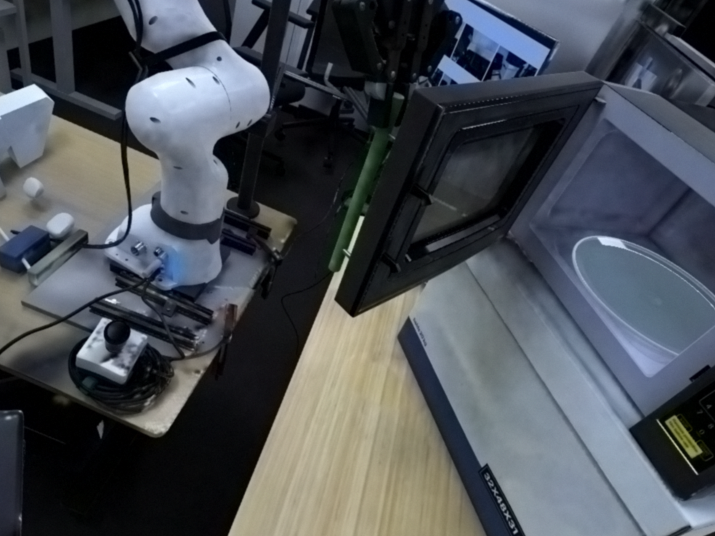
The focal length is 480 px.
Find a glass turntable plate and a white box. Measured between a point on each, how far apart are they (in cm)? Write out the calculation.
Glass turntable plate: at (630, 290), depth ≈ 66.6 cm
White box: at (109, 341), depth ≈ 68.5 cm
Difference in the image plane ≈ 73.4 cm
Depth difference = 68.5 - 66.6 = 1.9 cm
Distance = sqrt(difference in the image plane^2 + depth difference^2) = sqrt(73.4^2 + 1.9^2) = 73.4 cm
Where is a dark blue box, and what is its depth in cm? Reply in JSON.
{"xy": [35, 236], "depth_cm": 89.7}
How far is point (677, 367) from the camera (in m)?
0.514
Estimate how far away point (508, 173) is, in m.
0.625
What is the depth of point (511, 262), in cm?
72.0
